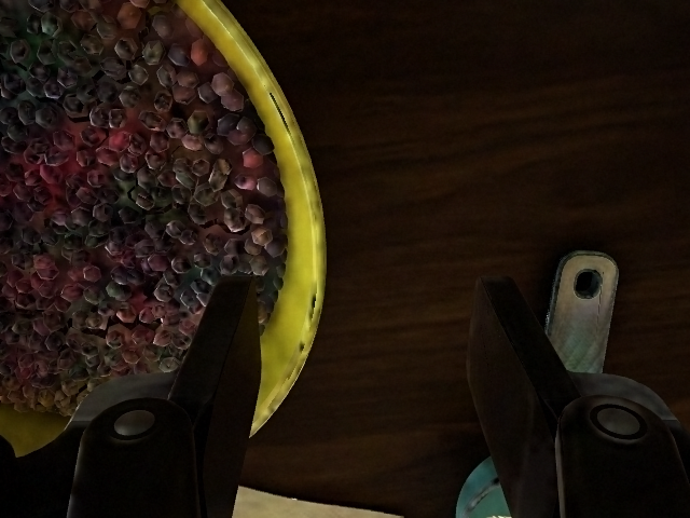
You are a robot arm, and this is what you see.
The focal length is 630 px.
The surface at (175, 351) lies at roughly 18.9cm from the camera.
Of the pair the small teal measuring cup at (582, 330) and the surface at (312, 283), the one farther out is the small teal measuring cup at (582, 330).
Relative to the camera, the surface at (428, 73) sits at a depth of 19.9cm.
A straight line from the surface at (155, 125) to the small teal measuring cup at (582, 330) would be 16.0cm long.
From where the picture was taken, the surface at (490, 111) is about 20.4cm away.
Seen from the camera, the surface at (289, 357) lies at a depth of 17.1cm.
